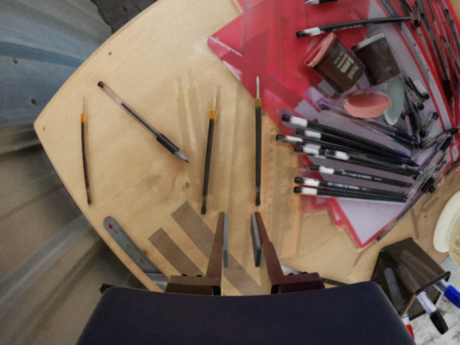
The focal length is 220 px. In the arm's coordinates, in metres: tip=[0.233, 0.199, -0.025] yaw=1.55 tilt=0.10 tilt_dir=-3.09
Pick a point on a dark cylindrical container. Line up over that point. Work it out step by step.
Dark cylindrical container: pixel (326, 63)
Going straight down, the gripper lands at: (238, 202)
Error right in the image ≈ 0.073 m
Error up in the image ≈ 0.139 m
Image right, in the arm's axes = (cos(yaw), sin(yaw)) = (cos(1.55), sin(1.55)) = (0.021, 1.000)
Image up, in the arm's axes = (-sin(yaw), cos(yaw)) = (-1.000, 0.021)
Move = error right × image right + error up × image up = 0.073 × (0.021, 1.000) + 0.139 × (-1.000, 0.021) = (-0.137, 0.076) m
New position = tip + move = (0.233, 0.199) + (-0.137, 0.076) = (0.096, 0.275) m
Distance to move = √((-0.137)² + 0.076²) = 0.157 m
Already lined up (within 0.02 m)? 0.157 ≥ 0.02, so no
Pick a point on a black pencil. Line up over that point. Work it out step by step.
Black pencil: pixel (333, 139)
Going straight down, the gripper lands at: (238, 202)
Error right in the image ≈ 0.093 m
Error up in the image ≈ 0.071 m
Image right, in the arm's axes = (cos(yaw), sin(yaw)) = (cos(1.55), sin(1.55)) = (0.021, 1.000)
Image up, in the arm's axes = (-sin(yaw), cos(yaw)) = (-1.000, 0.021)
Move = error right × image right + error up × image up = 0.093 × (0.021, 1.000) + 0.071 × (-1.000, 0.021) = (-0.069, 0.094) m
New position = tip + move = (0.233, 0.199) + (-0.069, 0.094) = (0.164, 0.293) m
Distance to move = √((-0.069)² + 0.094²) = 0.117 m
Already lined up (within 0.02 m)? 0.117 ≥ 0.02, so no
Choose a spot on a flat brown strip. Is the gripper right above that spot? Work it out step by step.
Flat brown strip: pixel (190, 266)
Going straight down, the gripper lands at: (238, 202)
Error right in the image ≈ -0.056 m
Error up in the image ≈ -0.085 m
Image right, in the arm's axes = (cos(yaw), sin(yaw)) = (cos(1.55), sin(1.55)) = (0.021, 1.000)
Image up, in the arm's axes = (-sin(yaw), cos(yaw)) = (-1.000, 0.021)
Move = error right × image right + error up × image up = -0.056 × (0.021, 1.000) + (-0.085) × (-1.000, 0.021) = (0.084, -0.058) m
New position = tip + move = (0.233, 0.199) + (0.084, -0.058) = (0.317, 0.141) m
Distance to move = √(0.084² + (-0.058)²) = 0.102 m
Lined up (within 0.02 m)? 0.102 ≥ 0.02, so no
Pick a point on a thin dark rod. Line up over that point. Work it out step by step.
Thin dark rod: pixel (212, 112)
Going straight down, the gripper lands at: (238, 202)
Error right in the image ≈ -0.024 m
Error up in the image ≈ 0.093 m
Image right, in the arm's axes = (cos(yaw), sin(yaw)) = (cos(1.55), sin(1.55)) = (0.021, 1.000)
Image up, in the arm's axes = (-sin(yaw), cos(yaw)) = (-1.000, 0.021)
Move = error right × image right + error up × image up = -0.024 × (0.021, 1.000) + 0.093 × (-1.000, 0.021) = (-0.094, -0.022) m
New position = tip + move = (0.233, 0.199) + (-0.094, -0.022) = (0.139, 0.177) m
Distance to move = √((-0.094)² + (-0.022)²) = 0.097 m
Already lined up (within 0.02 m)? 0.097 ≥ 0.02, so no
